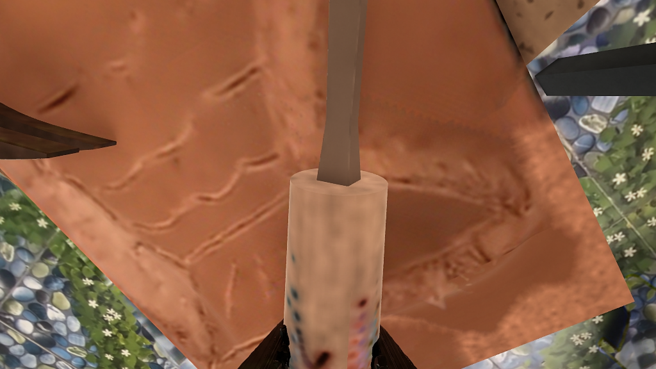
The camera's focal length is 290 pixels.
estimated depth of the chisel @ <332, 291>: 61 mm
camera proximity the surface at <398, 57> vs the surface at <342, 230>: the surface at <342, 230>
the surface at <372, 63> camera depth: 93 mm
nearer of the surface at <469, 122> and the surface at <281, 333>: the surface at <281, 333>
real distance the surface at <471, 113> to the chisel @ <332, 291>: 74 mm
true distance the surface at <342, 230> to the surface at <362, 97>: 55 mm
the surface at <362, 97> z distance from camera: 96 mm
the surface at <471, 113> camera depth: 96 mm
